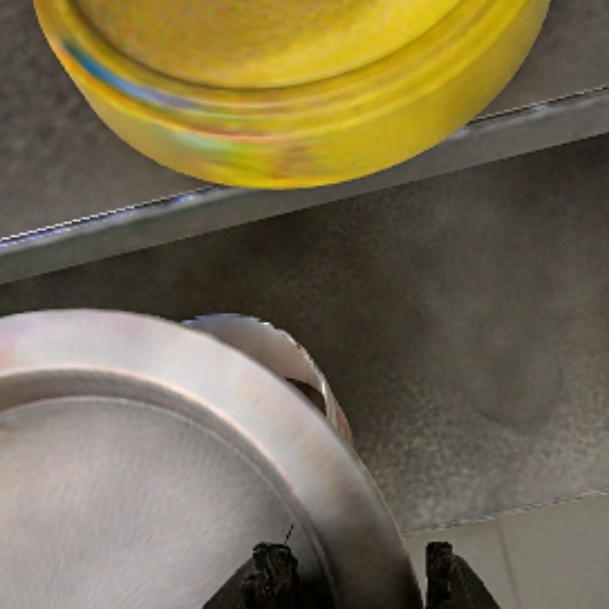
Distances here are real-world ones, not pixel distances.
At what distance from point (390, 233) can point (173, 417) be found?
374mm

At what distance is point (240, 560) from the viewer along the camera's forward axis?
10.3 centimetres

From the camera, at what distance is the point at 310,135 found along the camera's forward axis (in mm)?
134

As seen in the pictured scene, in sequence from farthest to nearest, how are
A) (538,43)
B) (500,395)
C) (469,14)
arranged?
(500,395), (538,43), (469,14)

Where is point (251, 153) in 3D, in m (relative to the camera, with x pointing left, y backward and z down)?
(0.010, -0.140, -0.029)

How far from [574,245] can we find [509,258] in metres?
0.042

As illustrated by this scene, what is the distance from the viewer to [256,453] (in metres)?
0.102

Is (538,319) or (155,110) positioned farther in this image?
(538,319)

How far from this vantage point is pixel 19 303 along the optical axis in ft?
1.683

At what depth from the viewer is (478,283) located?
0.450m

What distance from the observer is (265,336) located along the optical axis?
371 millimetres

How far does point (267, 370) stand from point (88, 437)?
3.2cm

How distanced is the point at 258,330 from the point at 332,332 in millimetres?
106

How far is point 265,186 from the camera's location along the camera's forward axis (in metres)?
0.151

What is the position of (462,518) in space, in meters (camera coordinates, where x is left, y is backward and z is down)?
(-0.092, -0.407, 0.124)

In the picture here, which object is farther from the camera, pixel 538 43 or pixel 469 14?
pixel 538 43

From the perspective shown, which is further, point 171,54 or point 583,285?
point 583,285

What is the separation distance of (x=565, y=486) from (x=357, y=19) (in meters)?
0.338

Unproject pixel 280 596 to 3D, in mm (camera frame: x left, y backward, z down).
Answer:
(3, -84, 34)

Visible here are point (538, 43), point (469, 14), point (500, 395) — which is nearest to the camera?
point (469, 14)

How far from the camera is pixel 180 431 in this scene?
11.2 cm

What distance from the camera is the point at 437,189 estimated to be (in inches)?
18.76

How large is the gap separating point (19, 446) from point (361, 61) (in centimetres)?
9.0
